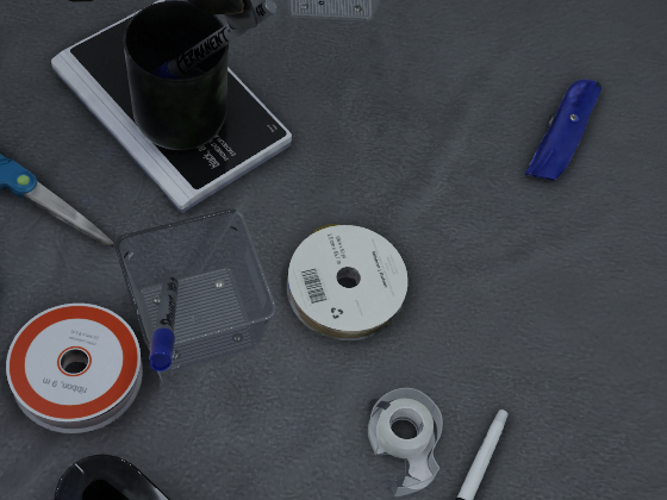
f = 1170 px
quick check: the surface at 304,35 or the surface at 368,323 closer to cam?
Answer:
the surface at 368,323
How far away does the ribbon spool at pixel 100,350 sit from the point where this was shot, in mm?
Answer:
920 mm
Am I right that the surface at 117,388 is closer to the camera than the surface at 4,133, or not? Reply YES or NO.
Answer:
YES
Need depth of the surface at 360,114 from the camera. (in mm)
Answer:
1081 mm
Give me the direct distance from the ribbon spool at pixel 100,350 to the surface at 304,35. (in mm)
Answer:
382 mm
